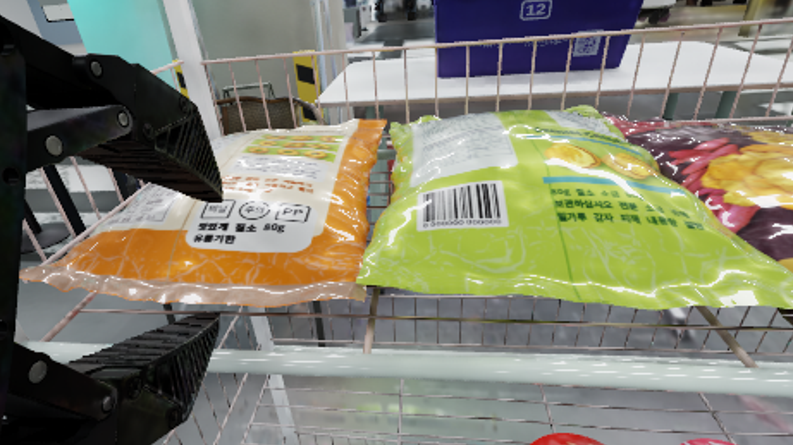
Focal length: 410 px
For alignment with the spot at pixel (725, 188), how much vertical motion in the tool frame does the gripper need? Use centimeters. Round it. Format: JSON Use signs: + is up. -> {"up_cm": 3}
on the wrist cam picture how far up or down is the spot at pixel (559, 146) from where the fingers aim
Use centimeters. Round it. Format: JSON Use signs: + is up. -> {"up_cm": 6}
Estimate the straight-line distance from the gripper tips to the spot at pixel (274, 141). Use centimeters. Round it. Format: JSON -> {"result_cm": 12}
